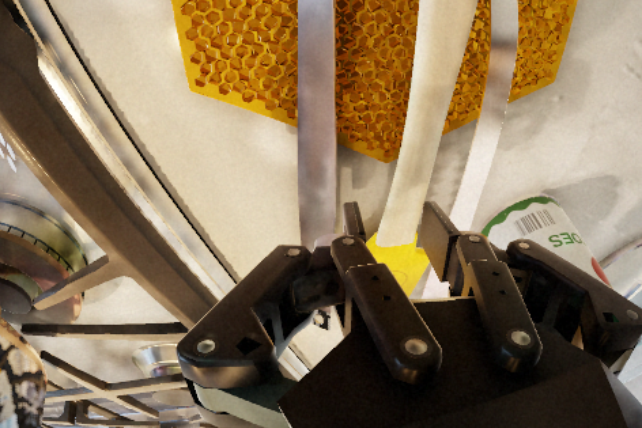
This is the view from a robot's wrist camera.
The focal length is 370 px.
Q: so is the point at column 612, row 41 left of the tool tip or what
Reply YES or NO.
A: NO.
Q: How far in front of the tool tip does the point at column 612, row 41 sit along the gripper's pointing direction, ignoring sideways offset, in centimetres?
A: 0.9 cm or so.
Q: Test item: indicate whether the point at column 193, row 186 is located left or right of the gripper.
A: I'd say left.
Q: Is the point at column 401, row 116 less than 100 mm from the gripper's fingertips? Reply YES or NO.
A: YES.
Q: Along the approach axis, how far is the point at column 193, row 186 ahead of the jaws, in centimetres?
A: Around 1.5 cm forward.
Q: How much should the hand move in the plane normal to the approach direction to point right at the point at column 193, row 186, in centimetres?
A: Go 9.6 cm left and 1.5 cm up.
